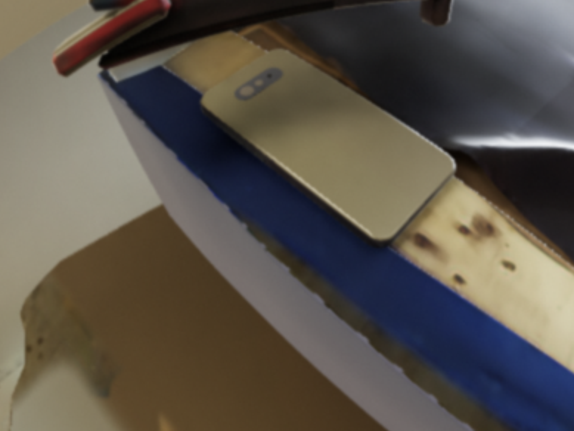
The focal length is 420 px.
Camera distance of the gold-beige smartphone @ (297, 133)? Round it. 0.26 metres
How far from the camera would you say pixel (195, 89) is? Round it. 0.30 metres
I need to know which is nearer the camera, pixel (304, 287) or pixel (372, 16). pixel (304, 287)
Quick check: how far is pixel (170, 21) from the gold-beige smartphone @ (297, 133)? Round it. 0.11 metres
